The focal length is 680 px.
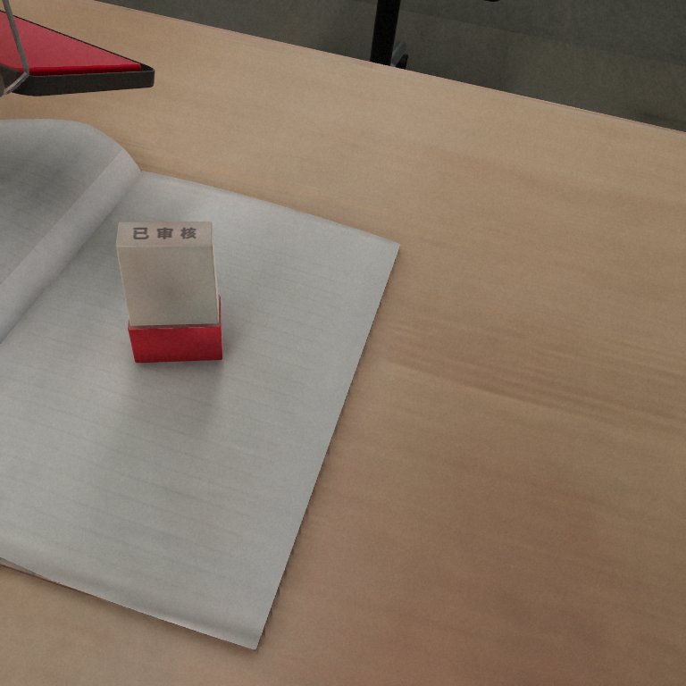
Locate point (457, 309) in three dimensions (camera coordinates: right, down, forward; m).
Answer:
(0.056, -0.016, 0.335)

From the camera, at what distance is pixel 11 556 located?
0.766 feet

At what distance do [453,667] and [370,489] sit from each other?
69 mm

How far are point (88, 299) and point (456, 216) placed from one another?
199 millimetres

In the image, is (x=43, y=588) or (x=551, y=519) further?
(x=551, y=519)

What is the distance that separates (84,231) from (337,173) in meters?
0.14

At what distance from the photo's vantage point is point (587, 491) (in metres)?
0.28

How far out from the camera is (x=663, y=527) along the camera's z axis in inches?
10.59

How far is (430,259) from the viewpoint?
0.36m

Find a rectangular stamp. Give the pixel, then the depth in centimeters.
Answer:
[171,312], 27.2 centimeters

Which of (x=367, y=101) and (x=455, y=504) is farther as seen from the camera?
(x=367, y=101)

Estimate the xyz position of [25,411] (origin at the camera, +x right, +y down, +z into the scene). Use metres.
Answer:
(-0.126, 0.027, 0.271)

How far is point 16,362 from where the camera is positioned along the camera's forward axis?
0.29m

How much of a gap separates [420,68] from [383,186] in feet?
5.45

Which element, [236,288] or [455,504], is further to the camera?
[236,288]

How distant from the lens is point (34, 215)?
31.6cm

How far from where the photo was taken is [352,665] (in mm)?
225

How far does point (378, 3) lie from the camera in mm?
1465
